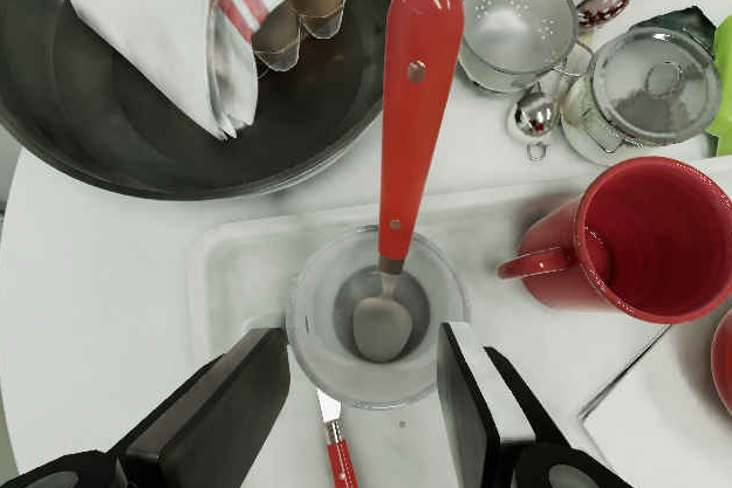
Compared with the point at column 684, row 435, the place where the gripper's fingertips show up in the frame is higher.
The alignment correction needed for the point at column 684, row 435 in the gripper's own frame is 23.0 cm right and 13.6 cm down.
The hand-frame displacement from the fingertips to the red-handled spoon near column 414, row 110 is 1.4 cm right, 6.1 cm up and 1.6 cm forward.
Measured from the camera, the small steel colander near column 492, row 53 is 24.4 cm away.
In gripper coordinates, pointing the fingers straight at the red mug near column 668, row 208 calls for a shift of 18.2 cm right and 2.9 cm up.
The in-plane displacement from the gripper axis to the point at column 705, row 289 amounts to 18.0 cm right and 1.1 cm down.
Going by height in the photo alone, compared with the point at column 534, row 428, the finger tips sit higher.
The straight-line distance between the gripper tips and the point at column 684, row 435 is 28.2 cm.
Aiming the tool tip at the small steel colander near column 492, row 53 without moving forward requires 9.8 cm right and 15.5 cm up.
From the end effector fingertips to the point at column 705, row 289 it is 19.5 cm.
